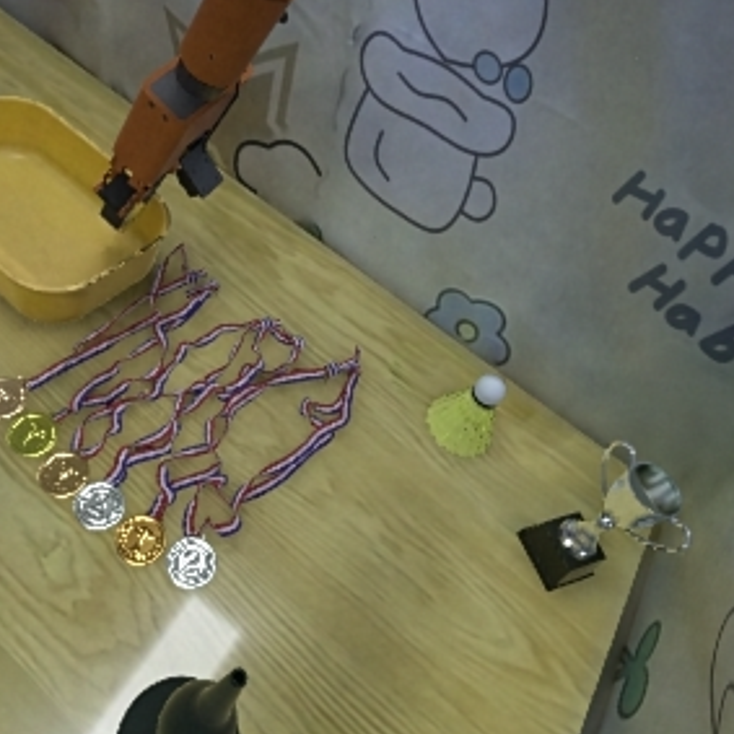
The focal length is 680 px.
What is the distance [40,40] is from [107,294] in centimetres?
44.5

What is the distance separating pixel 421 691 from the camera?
0.53 metres

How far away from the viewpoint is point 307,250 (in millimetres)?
743

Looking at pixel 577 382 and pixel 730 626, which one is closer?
pixel 730 626

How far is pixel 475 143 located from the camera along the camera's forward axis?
0.60m

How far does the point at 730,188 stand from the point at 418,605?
38.1cm

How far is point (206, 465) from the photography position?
56.5 centimetres

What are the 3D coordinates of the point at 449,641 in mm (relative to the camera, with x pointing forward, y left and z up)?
(559, -58, -203)

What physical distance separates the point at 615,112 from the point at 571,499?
0.35 metres

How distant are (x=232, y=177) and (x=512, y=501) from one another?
18.17 inches

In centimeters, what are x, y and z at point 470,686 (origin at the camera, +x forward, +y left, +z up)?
(54.7, -7.1, -22.9)

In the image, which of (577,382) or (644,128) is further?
(577,382)

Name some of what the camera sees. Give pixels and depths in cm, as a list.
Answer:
- silver trophy cup (639, 507): 52.4 cm
- bronze medal (71, 473): 51.9 cm
- striped medal ribbon (172, 320): 62.6 cm

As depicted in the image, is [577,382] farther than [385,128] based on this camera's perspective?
Yes

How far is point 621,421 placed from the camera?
2.291 feet

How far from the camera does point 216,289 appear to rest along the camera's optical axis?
662 millimetres

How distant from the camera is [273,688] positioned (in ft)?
1.62

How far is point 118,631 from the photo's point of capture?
0.48 metres
